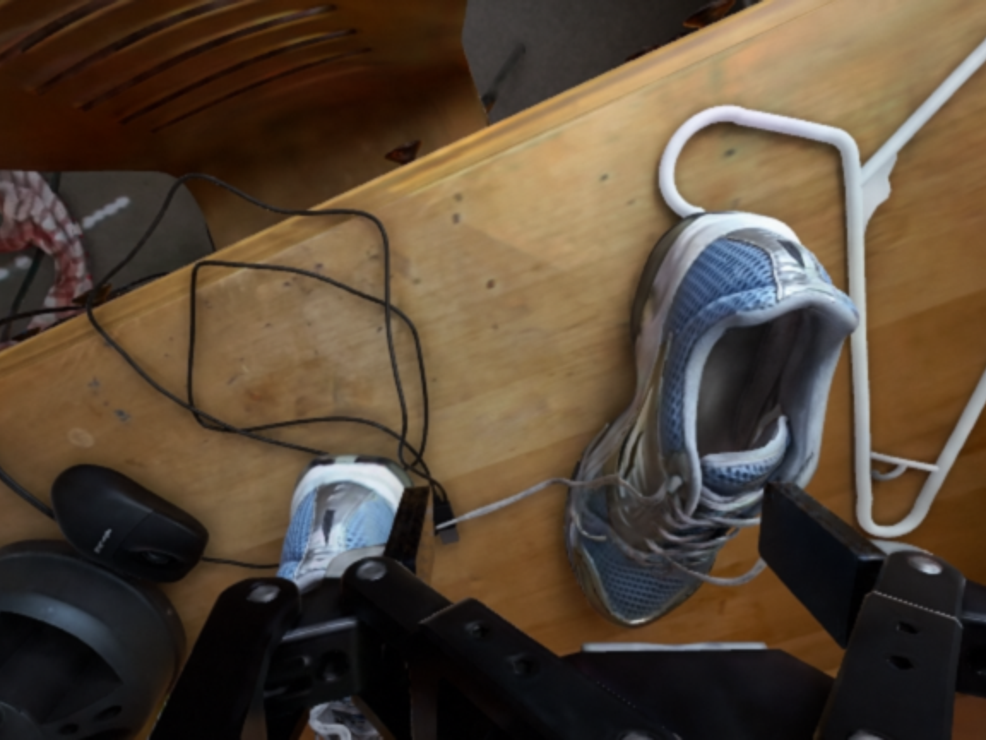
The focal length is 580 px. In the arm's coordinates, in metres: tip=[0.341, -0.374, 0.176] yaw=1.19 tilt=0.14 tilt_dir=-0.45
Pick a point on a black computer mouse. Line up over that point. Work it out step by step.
Black computer mouse: at (113, 518)
Where the gripper would land: (530, 312)
Offset right in the picture ≈ -0.271 m
Offset up in the picture ≈ -0.126 m
Picture right, in the arm's axes = (cos(yaw), sin(yaw)) = (cos(1.19), sin(1.19)) = (0.372, 0.928)
Picture up, in the arm's axes = (-sin(yaw), cos(yaw)) = (-0.928, 0.372)
Move = offset right × picture right + offset up × picture up = -0.271 × (0.372, 0.928) + (-0.126) × (-0.928, 0.372) = (0.016, -0.298) m
Goal = tip + move = (0.341, -0.374) + (0.016, -0.298) = (0.357, -0.672) m
Length of the move = √(0.016² + (-0.298)²) = 0.298 m
Lined up to begin with (within 0.02 m)? 0.298 ≥ 0.02, so no
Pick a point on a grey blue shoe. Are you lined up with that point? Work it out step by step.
Grey blue shoe: at (726, 281)
Where the gripper would land: (530, 312)
Offset right in the picture ≈ 0.081 m
Offset up in the picture ≈ 0.035 m
Picture right, in the arm's axes = (cos(yaw), sin(yaw)) = (cos(1.19), sin(1.19)) = (0.372, 0.928)
Picture up, in the arm's axes = (-sin(yaw), cos(yaw)) = (-0.928, 0.372)
Move = offset right × picture right + offset up × picture up = 0.081 × (0.372, 0.928) + 0.035 × (-0.928, 0.372) = (-0.002, 0.088) m
Goal = tip + move = (0.341, -0.374) + (-0.002, 0.088) = (0.339, -0.286) m
Length of the move = √((-0.002)² + 0.088²) = 0.088 m
Lined up (within 0.02 m)? 0.088 ≥ 0.02, so no
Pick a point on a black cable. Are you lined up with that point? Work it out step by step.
Black cable: at (440, 516)
Where the gripper would land: (530, 312)
Offset right in the picture ≈ -0.059 m
Offset up in the picture ≈ -0.140 m
Picture right, in the arm's axes = (cos(yaw), sin(yaw)) = (cos(1.19), sin(1.19)) = (0.372, 0.928)
Picture up, in the arm's axes = (-sin(yaw), cos(yaw)) = (-0.928, 0.372)
Move = offset right × picture right + offset up × picture up = -0.059 × (0.372, 0.928) + (-0.140) × (-0.928, 0.372) = (0.108, -0.107) m
Goal = tip + move = (0.341, -0.374) + (0.108, -0.107) = (0.449, -0.481) m
Length of the move = √(0.108² + (-0.107)²) = 0.152 m
Lined up (within 0.02 m)? 0.152 ≥ 0.02, so no
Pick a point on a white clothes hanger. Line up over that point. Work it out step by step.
White clothes hanger: at (868, 185)
Where the gripper would land: (530, 312)
Offset right in the picture ≈ 0.181 m
Offset up in the picture ≈ 0.069 m
Picture right, in the arm's axes = (cos(yaw), sin(yaw)) = (cos(1.19), sin(1.19)) = (0.372, 0.928)
Picture up, in the arm's axes = (-sin(yaw), cos(yaw)) = (-0.928, 0.372)
Move = offset right × picture right + offset up × picture up = 0.181 × (0.372, 0.928) + 0.069 × (-0.928, 0.372) = (0.003, 0.194) m
Goal = tip + move = (0.341, -0.374) + (0.003, 0.194) = (0.344, -0.180) m
Length of the move = √(0.003² + 0.194²) = 0.194 m
Lined up to begin with (within 0.02 m)? 0.194 ≥ 0.02, so no
